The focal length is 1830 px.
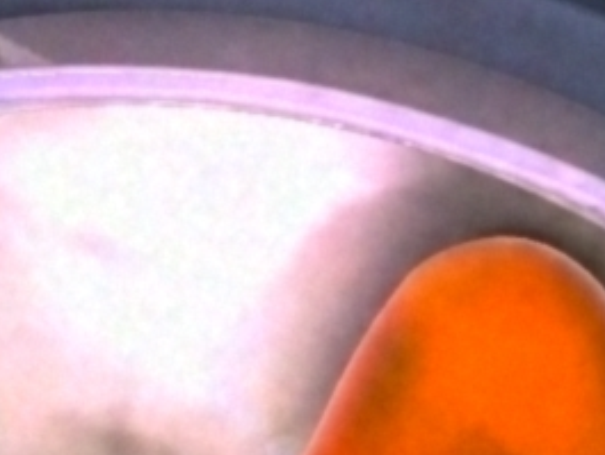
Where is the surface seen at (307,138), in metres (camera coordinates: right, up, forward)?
(0.000, 0.008, 0.156)

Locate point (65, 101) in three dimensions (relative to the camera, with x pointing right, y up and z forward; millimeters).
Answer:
(-14, 7, 105)

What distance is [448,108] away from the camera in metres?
0.10

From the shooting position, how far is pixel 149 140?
0.16 metres

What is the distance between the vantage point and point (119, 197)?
0.527 feet

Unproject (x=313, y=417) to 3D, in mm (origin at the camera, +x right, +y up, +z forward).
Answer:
(1, -17, 168)

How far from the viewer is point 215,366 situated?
16.7 centimetres

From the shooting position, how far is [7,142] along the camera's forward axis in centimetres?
15.9

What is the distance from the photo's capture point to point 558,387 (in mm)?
141

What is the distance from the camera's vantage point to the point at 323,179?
158 millimetres

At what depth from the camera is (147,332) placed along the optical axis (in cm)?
16.6

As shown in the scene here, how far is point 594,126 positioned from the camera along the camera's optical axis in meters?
0.10
